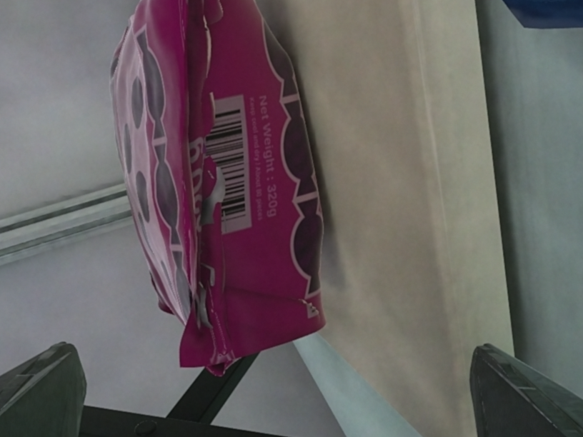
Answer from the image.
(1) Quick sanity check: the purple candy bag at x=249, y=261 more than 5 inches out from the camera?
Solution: yep
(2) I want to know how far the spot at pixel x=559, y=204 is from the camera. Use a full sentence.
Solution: The spot at pixel x=559, y=204 appears at a camera distance of 8.0 inches.
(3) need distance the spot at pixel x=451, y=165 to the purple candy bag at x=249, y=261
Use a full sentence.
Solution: The spot at pixel x=451, y=165 and the purple candy bag at x=249, y=261 sit about 3.3 inches from each other.
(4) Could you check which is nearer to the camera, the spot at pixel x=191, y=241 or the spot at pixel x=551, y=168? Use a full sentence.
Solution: Between the spot at pixel x=191, y=241 and the spot at pixel x=551, y=168, the one more in the foreground is the spot at pixel x=551, y=168.
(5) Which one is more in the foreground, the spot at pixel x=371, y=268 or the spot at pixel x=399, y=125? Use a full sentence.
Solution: Of the spot at pixel x=371, y=268 and the spot at pixel x=399, y=125, nearest the camera position is the spot at pixel x=399, y=125.
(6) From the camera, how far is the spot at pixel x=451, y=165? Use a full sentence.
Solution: Measured from the camera, the spot at pixel x=451, y=165 is 8.0 inches away.
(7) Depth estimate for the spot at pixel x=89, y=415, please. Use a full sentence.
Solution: The estimated depth of the spot at pixel x=89, y=415 from the camera is 13.3 inches.
